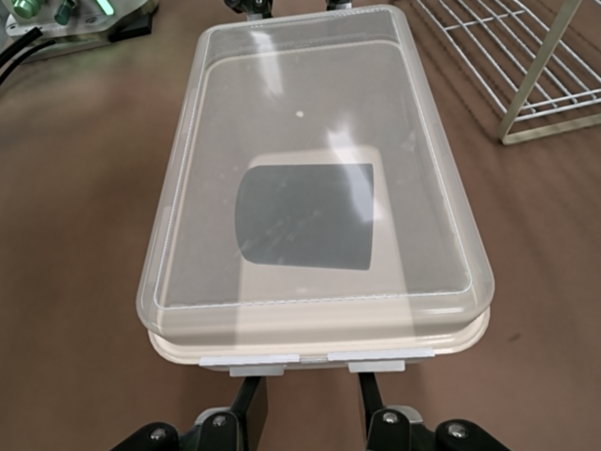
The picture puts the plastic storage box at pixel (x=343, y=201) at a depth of 135 mm.
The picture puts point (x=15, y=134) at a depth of 399 mm.
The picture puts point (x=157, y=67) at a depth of 438 mm.
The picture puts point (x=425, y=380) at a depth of 219 mm.
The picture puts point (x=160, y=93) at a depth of 408 mm.
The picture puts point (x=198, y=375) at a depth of 236 mm.
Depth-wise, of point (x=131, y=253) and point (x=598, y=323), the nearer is point (x=598, y=323).
